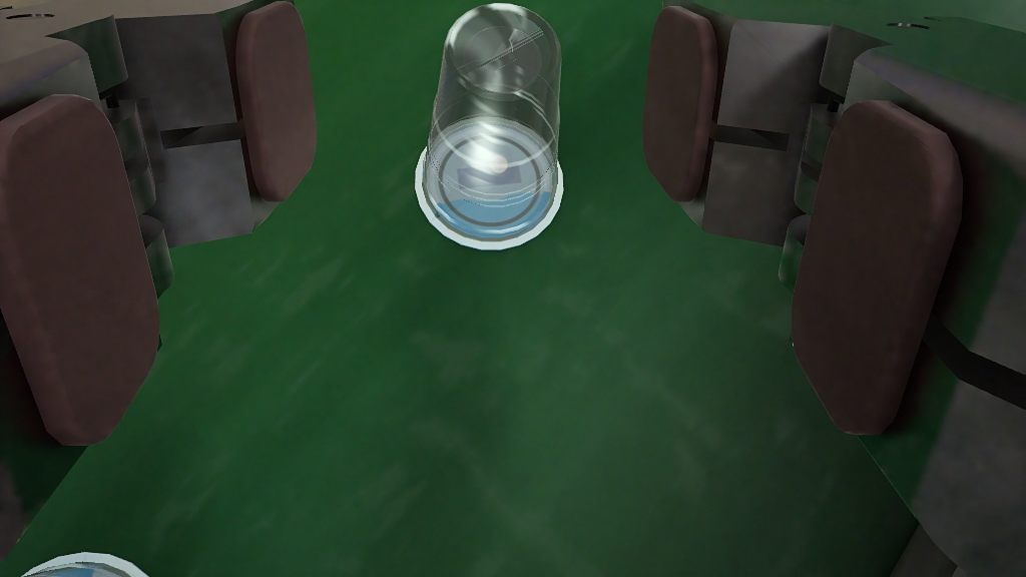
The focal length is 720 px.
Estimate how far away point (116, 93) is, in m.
0.097
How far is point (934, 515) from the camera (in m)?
0.061
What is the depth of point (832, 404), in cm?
7.2
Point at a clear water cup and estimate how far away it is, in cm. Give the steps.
Location: (486, 175)
Endpoints: (430, 126), (558, 126)
Size in the image = 558 - 430 = 128 px
Physical size ≈ 4.5 cm
Distance = focal length * physical size / size in the image = 720 * 4.5 / 128 = 25.3 cm
